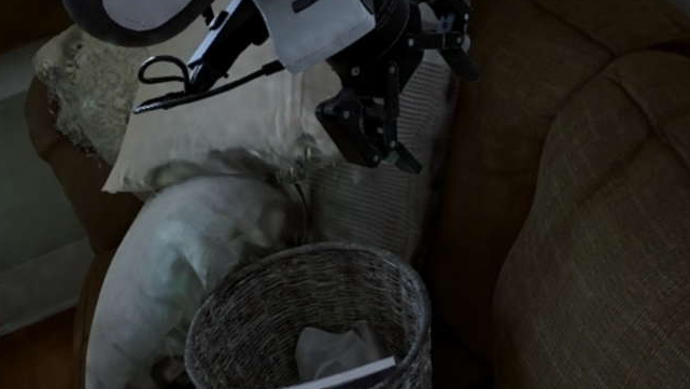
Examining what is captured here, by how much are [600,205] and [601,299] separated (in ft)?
0.335

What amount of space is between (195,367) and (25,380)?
135.0cm

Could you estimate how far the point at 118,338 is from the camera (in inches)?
51.80

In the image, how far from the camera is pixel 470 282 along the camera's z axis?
1259mm

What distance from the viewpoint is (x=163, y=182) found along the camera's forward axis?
133.1 cm

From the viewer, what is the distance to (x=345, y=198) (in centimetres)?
125.3

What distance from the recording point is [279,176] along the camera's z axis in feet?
3.942

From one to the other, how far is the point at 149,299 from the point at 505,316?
476mm

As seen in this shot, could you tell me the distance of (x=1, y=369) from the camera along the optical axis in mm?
2268

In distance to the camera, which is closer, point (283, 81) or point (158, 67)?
point (283, 81)

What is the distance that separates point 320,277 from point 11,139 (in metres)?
1.178

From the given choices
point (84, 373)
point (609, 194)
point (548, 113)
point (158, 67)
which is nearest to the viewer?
point (609, 194)

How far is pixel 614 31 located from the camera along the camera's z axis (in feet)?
3.605

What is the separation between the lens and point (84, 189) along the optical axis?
1.742m

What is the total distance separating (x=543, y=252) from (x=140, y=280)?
54.8 cm

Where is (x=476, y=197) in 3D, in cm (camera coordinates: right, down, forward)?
(16.8, 0.4, 122.4)

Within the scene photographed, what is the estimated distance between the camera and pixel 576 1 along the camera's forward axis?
115.9 cm

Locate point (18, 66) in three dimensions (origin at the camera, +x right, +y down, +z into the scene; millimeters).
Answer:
(-733, -288, 2110)

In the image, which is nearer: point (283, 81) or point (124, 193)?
point (283, 81)

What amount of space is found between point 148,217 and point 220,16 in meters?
0.675

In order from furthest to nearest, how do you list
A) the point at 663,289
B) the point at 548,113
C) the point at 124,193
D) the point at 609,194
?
1. the point at 124,193
2. the point at 548,113
3. the point at 609,194
4. the point at 663,289

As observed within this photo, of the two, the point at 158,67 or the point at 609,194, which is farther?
the point at 158,67

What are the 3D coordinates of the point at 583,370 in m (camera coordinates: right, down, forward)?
(0.221, 0.162, 0.892)
